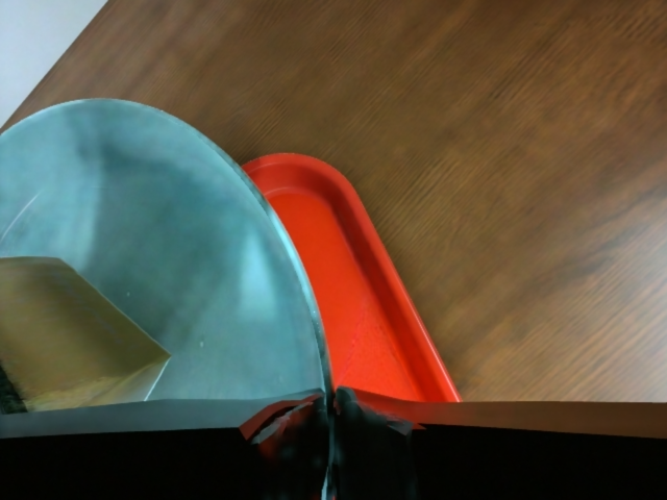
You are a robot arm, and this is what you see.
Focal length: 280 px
How far is the spot at pixel (x=533, y=134) from where the picture was taken? -> Somewhere near 5.5 inches.
How far is the spot at pixel (x=558, y=194) from where the picture was taken? -> Somewhere near 5.2 inches.
How far is the spot at pixel (x=641, y=214) from where the picture was taken? -> Somewhere near 4.8 inches.
